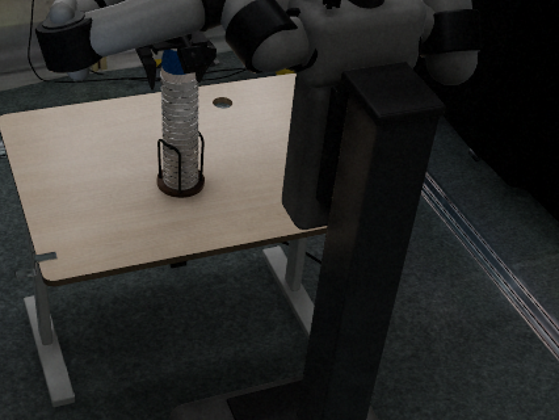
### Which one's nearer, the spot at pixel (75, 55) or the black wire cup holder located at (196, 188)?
The spot at pixel (75, 55).

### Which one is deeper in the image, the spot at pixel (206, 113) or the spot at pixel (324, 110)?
The spot at pixel (206, 113).

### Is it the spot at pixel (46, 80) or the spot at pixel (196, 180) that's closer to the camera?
The spot at pixel (196, 180).

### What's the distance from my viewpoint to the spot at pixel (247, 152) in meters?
2.25 metres.

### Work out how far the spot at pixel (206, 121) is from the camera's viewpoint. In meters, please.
2.34 metres.

